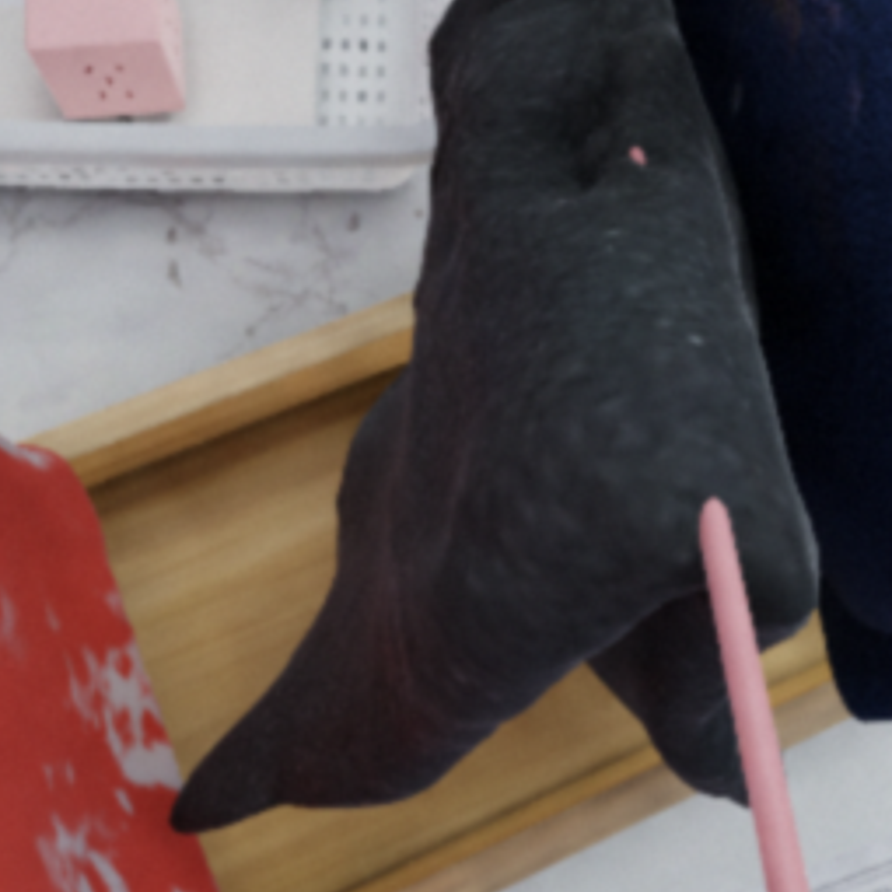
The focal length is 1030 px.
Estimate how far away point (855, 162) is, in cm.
18.4
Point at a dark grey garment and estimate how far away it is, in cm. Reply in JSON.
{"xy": [564, 372], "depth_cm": 15.0}
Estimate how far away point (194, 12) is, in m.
0.548
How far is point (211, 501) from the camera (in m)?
0.471
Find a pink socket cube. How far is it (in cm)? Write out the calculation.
Pixel: (99, 61)
Opposite edges: (24, 33), (181, 24)
Apparent size = sqrt((181 - 24)^2 + (33 - 24)^2) = 157 px
Physical size ≈ 7.6 cm
Depth = focal length * physical size / apparent size = 1030 * 7.6 / 157 = 49.9 cm
